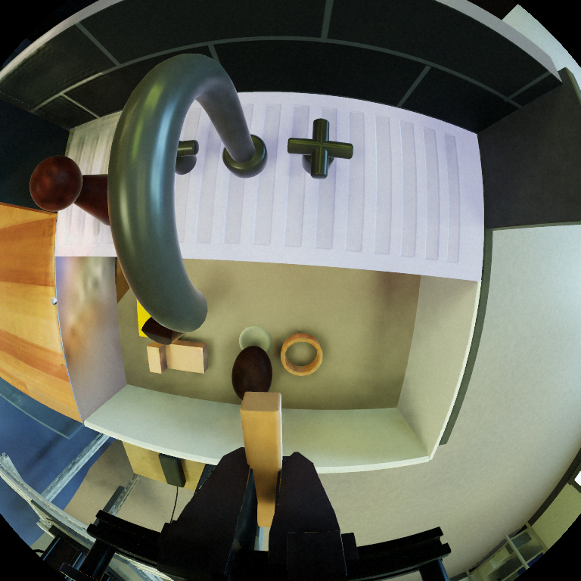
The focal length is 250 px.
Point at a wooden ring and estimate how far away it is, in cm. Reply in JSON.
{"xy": [302, 338], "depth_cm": 23.2}
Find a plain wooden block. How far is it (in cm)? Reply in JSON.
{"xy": [180, 360], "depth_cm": 23.6}
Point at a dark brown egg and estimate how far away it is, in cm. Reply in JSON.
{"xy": [248, 365], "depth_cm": 21.5}
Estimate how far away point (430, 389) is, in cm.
19.7
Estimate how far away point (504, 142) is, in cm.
10.6
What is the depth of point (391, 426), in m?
0.224
